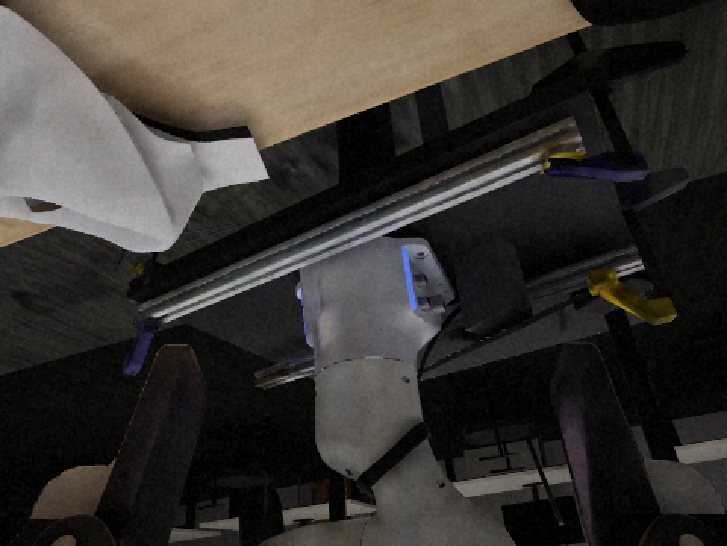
<question>distance camera pixel 645,417
(A) 68.2 cm
(B) 111.3 cm</question>
<answer>A</answer>
<question>Guess how far pixel 403,355 is from the lens.
(A) 116.4 cm
(B) 54.3 cm</question>
<answer>B</answer>
<question>Estimate depth: pixel 267,152.
(A) 132.4 cm
(B) 188.7 cm</question>
<answer>B</answer>
<question>Less than 20 cm between the lens and pixel 158,125?
(A) No
(B) Yes</question>
<answer>A</answer>
<question>camera distance: pixel 117,476 less than pixel 138,144?
(A) No
(B) Yes</question>
<answer>B</answer>
<question>Checking: how far is pixel 6,116 from my camera right now?
(A) 15.3 cm
(B) 37.9 cm
(C) 9.7 cm
(D) 24.1 cm</question>
<answer>B</answer>
<question>I need the actual distance from pixel 267,152 to pixel 403,355, not the on-screen one.
(A) 149.0 cm
(B) 77.2 cm</question>
<answer>A</answer>
